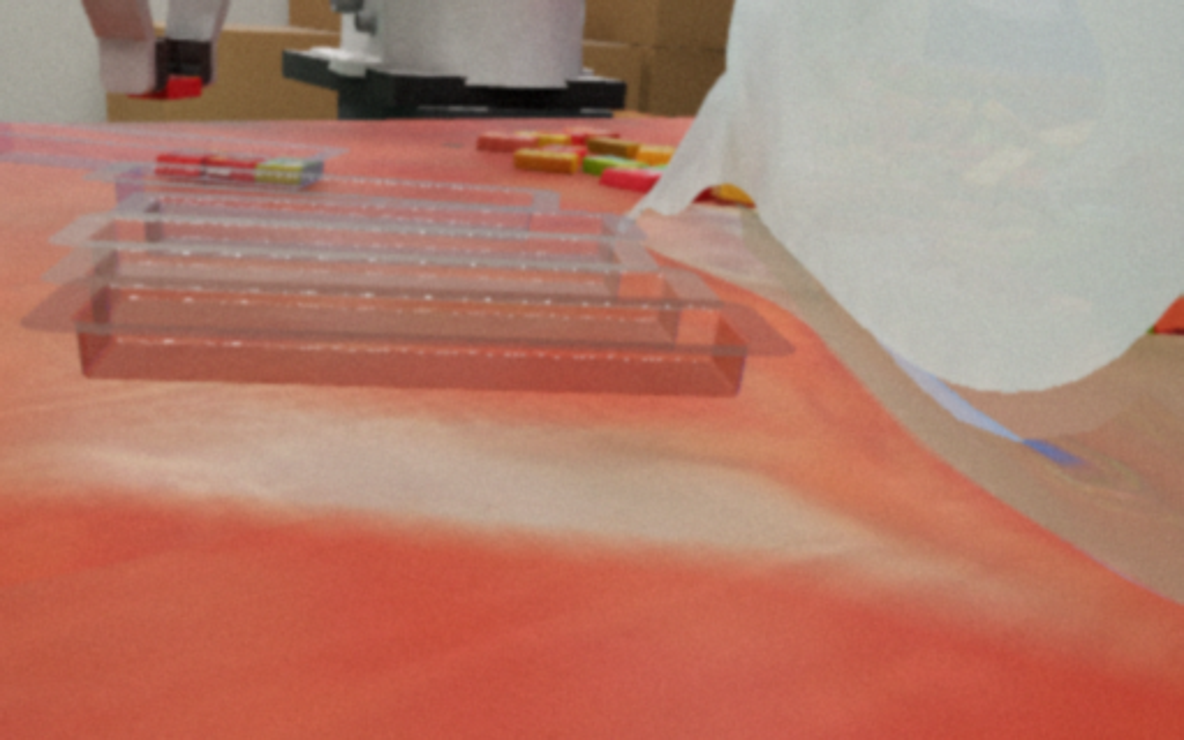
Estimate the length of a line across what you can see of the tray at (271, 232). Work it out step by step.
Actual span ~ 13.8 cm
Opposite edges: (65, 228), (649, 253)
Apparent span = sqrt((649 - 65)**2 + (253 - 228)**2) = 585 px
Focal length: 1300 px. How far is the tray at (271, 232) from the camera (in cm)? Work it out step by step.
Depth = focal length * actual span / apparent span = 1300 * 13.8 / 585 = 30.7 cm
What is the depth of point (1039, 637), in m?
0.161
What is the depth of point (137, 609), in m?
0.152
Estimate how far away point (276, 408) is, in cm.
22.5
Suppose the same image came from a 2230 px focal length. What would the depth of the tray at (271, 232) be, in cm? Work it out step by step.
Depth = focal length * actual span / apparent span = 2230 * 13.8 / 585 = 52.6 cm
